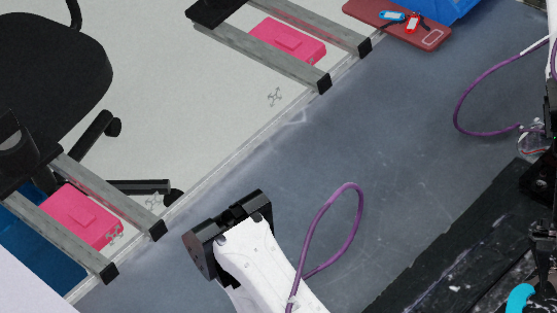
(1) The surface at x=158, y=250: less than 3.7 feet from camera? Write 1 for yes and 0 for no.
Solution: 0
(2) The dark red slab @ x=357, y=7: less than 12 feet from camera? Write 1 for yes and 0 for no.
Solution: 1
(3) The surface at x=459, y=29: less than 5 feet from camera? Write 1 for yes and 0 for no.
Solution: 0
